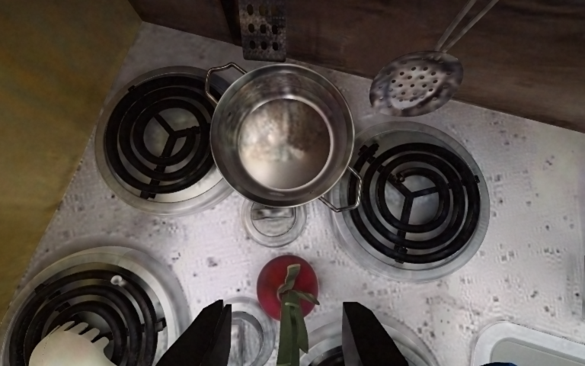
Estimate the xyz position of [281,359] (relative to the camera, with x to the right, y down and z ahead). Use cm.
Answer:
(-0.5, 8.4, 11.1)

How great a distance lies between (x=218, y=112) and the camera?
0.537ft

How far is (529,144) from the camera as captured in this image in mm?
211

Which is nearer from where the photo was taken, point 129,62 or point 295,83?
point 295,83

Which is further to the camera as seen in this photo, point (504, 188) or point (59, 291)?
point (504, 188)

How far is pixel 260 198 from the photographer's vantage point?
162 mm

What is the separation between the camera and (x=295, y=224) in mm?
190

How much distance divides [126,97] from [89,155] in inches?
2.45

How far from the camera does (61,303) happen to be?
0.167 meters

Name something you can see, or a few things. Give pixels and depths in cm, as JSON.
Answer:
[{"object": "silver slotted spatula", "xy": [268, 52], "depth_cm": 14.8}, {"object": "silver skimmer", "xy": [451, 91], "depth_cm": 13.3}, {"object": "silver pot", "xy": [311, 123], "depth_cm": 19.1}, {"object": "radish", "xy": [290, 284], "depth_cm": 15.3}]

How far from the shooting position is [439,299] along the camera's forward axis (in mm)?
186

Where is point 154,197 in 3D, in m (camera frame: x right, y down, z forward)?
(-0.112, 0.011, 0.191)

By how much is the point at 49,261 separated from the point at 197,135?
15.4cm

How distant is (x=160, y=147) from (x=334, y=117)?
0.148m

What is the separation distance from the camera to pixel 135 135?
7.42 inches

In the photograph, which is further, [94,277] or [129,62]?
[129,62]

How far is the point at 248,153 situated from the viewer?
192mm
